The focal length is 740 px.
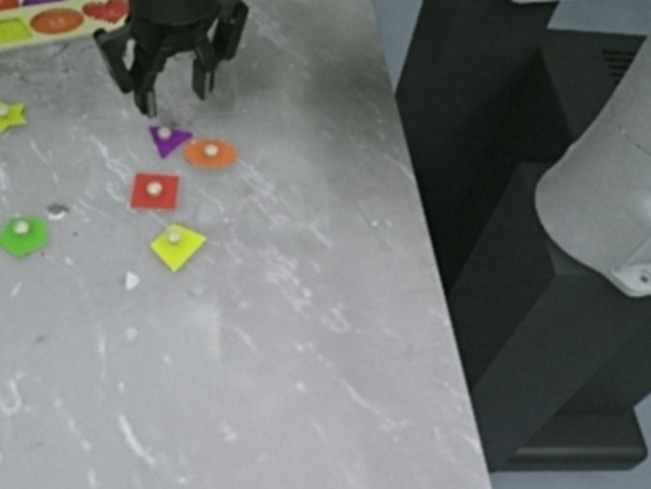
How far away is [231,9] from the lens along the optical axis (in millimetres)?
628

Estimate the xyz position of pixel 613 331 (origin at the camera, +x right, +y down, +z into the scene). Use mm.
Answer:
(315, 94, 824)

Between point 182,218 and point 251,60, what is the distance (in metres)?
0.234

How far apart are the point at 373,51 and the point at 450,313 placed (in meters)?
0.372

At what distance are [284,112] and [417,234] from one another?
0.198 meters

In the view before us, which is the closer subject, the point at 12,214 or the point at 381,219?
the point at 12,214

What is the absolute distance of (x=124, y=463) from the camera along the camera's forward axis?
1.811ft

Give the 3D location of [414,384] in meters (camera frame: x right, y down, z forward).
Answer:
(0.073, 0.114, 0.622)

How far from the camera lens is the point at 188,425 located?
0.575 meters

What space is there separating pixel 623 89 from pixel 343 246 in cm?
28.0

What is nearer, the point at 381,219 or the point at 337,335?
the point at 337,335

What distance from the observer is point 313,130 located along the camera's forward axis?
2.520 ft

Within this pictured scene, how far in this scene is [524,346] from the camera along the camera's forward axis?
0.838 m

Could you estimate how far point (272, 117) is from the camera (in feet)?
2.527

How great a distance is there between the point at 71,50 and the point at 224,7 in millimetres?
251

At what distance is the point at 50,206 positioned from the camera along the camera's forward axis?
2.187 feet

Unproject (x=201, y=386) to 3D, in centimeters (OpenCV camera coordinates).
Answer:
(-9.9, 11.1, 59.4)

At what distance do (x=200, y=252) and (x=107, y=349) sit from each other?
0.119 meters

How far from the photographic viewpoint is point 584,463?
1.278 m

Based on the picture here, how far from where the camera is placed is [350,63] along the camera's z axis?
0.837 metres
